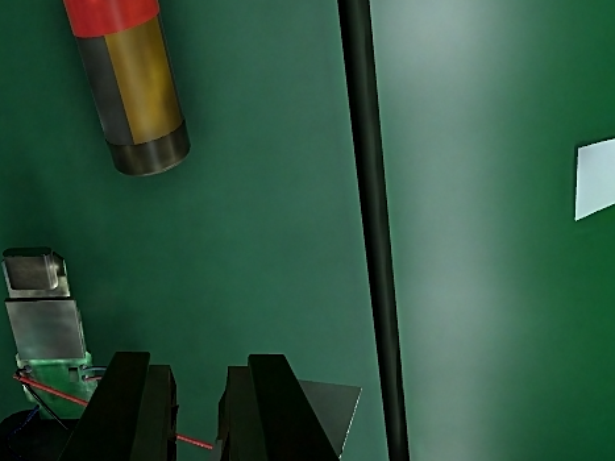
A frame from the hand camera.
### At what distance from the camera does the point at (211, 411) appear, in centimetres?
approx. 19.1 cm

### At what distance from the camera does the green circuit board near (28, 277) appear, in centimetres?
approx. 12.4 cm

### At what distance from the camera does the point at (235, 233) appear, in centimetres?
approx. 16.5 cm

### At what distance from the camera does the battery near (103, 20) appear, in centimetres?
approx. 12.2 cm

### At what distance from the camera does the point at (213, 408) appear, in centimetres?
approx. 19.1 cm

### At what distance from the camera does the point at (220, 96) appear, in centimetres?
approx. 14.9 cm

